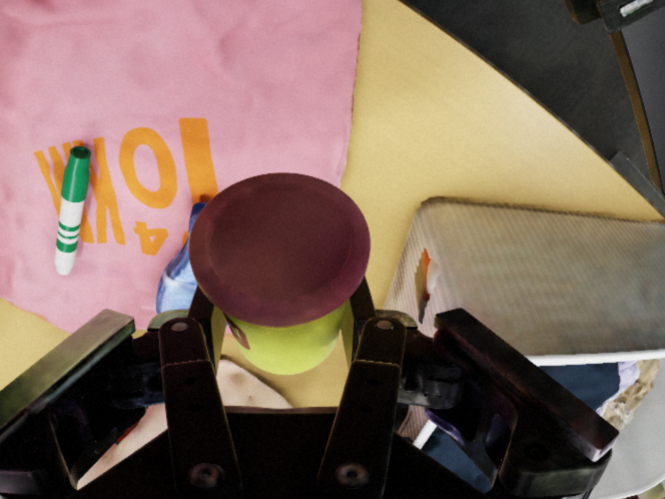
I need the depth offset of the green marker at pixel column 73, row 207 relative to the spot at column 14, row 34, please. In millimeters, please. 80 mm
the spot at column 574, row 46 or the spot at column 157, row 48 nearer to camera the spot at column 157, row 48
Does the camera see the spot at column 111, row 322 from a shorter distance than the spot at column 162, row 464? no
Where along the depth axis is the spot at column 87, row 43, counting from the camera in millimeters? 273 mm
